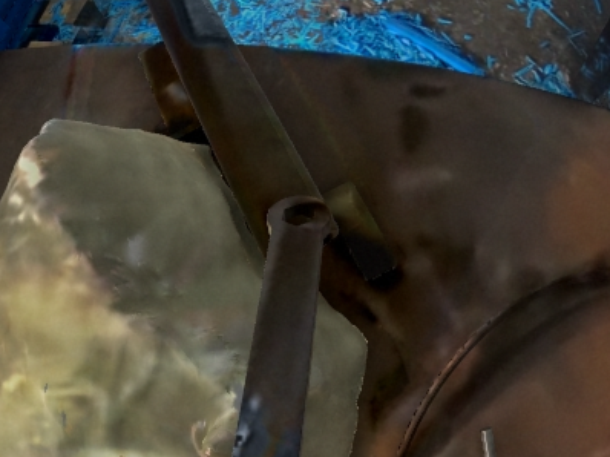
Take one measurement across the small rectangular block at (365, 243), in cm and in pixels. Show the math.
Physical size ≈ 6.2 cm
Edge pixels: (335, 188), (382, 274)
Size in pixels = √((382 − 335)² + (274 − 188)²) = 98 px
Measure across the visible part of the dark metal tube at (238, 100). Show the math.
Physical size ≈ 4.5 cm
Edge pixels: (199, 120), (261, 89)
Size in pixels = √((261 − 199)² + (120 − 89)²) = 69 px
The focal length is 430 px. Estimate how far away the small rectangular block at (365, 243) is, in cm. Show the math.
Distance from the camera = focal length × physical size ÷ size in pixels = 430 × 6.2 ÷ 98 = 27.2 cm
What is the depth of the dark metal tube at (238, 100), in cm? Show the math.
Distance from the camera = focal length × physical size ÷ size in pixels = 430 × 4.5 ÷ 69 = 28.0 cm
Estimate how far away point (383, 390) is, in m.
0.246
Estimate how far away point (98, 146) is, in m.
0.206
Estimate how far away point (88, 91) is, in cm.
33.1
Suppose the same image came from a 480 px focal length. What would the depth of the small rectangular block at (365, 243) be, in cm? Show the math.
Distance from the camera = focal length × physical size ÷ size in pixels = 480 × 6.2 ÷ 98 = 30.4 cm
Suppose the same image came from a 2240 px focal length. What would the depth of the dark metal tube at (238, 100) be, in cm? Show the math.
Distance from the camera = focal length × physical size ÷ size in pixels = 2240 × 4.5 ÷ 69 = 146.1 cm
